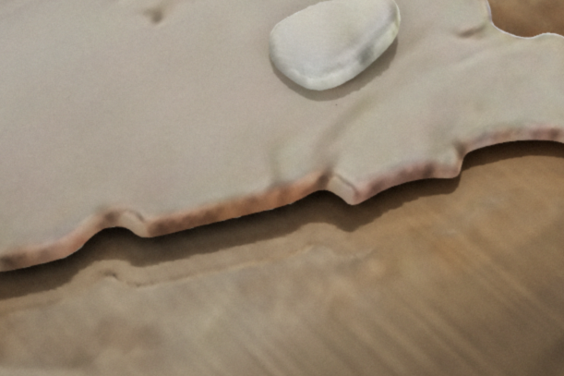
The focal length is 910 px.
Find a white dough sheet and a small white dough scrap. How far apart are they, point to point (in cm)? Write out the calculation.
White dough sheet: pixel (145, 130), depth ≈ 21.5 cm
Small white dough scrap: pixel (337, 54), depth ≈ 21.9 cm
Gap across the image ≈ 4.9 cm
Depth gap = 21.9 − 21.5 = 0.4 cm
Straight-line distance = √(gap across the image² + depth gap²) = √(4.9² + 0.4²) = 4.9 cm
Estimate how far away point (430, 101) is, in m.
0.22
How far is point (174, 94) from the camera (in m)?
0.22
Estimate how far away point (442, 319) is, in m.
0.20
